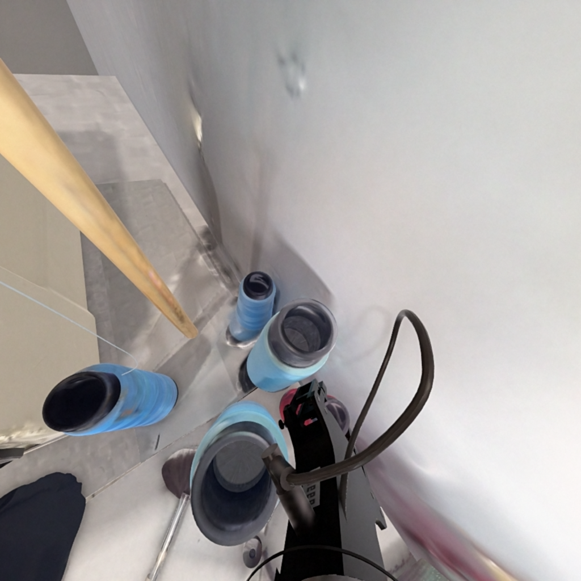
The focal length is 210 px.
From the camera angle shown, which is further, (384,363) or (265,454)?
(384,363)

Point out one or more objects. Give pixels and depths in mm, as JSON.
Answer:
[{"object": "wooden pole", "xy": [34, 131], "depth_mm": 60}, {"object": "small brown fan brush", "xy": [182, 458], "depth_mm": 237}, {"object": "light blue thread cone", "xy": [234, 477], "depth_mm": 160}, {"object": "grey bobbin", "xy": [255, 550], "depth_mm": 213}]

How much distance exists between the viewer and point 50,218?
0.27m

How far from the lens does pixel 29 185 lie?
27.4 cm

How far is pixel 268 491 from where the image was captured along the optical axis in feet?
0.35

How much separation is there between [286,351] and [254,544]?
232 mm

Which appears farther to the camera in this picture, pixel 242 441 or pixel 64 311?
pixel 64 311

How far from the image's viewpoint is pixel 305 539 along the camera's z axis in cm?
8.0

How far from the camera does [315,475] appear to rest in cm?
7.1

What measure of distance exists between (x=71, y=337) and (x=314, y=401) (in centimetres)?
27.3

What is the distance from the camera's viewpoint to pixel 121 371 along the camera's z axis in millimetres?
147

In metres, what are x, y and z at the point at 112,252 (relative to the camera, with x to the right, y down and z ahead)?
(-0.092, -0.020, 0.107)

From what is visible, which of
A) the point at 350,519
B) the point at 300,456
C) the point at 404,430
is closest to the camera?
the point at 404,430

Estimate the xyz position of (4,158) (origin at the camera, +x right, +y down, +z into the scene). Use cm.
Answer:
(-39.3, -18.1, 28.5)

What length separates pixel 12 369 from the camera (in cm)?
15.7

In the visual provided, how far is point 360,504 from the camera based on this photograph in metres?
0.11

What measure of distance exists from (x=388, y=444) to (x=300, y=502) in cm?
5.1

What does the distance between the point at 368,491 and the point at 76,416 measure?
0.20 metres
